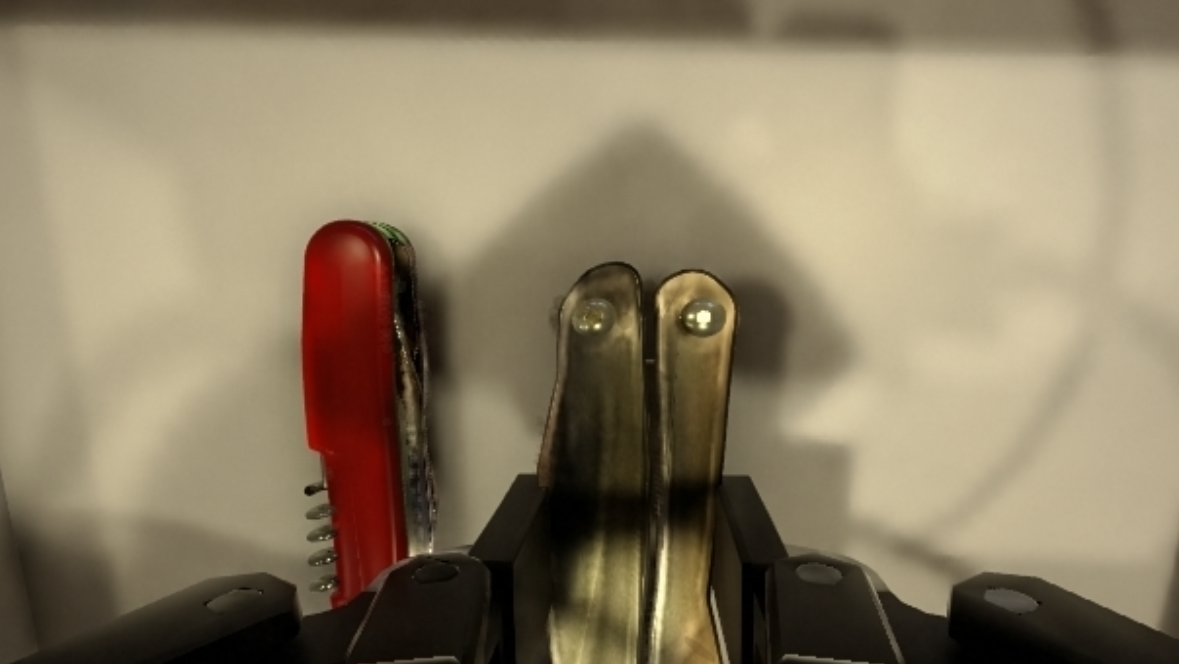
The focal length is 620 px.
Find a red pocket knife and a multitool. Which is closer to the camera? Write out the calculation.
Red pocket knife: pixel (385, 405), depth ≈ 12.8 cm
Multitool: pixel (668, 461), depth ≈ 10.5 cm
Comparison: 10.5 < 12.8
Closer to the camera: multitool
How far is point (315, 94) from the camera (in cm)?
13.0
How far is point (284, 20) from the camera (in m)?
0.13
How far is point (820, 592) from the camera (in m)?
0.07
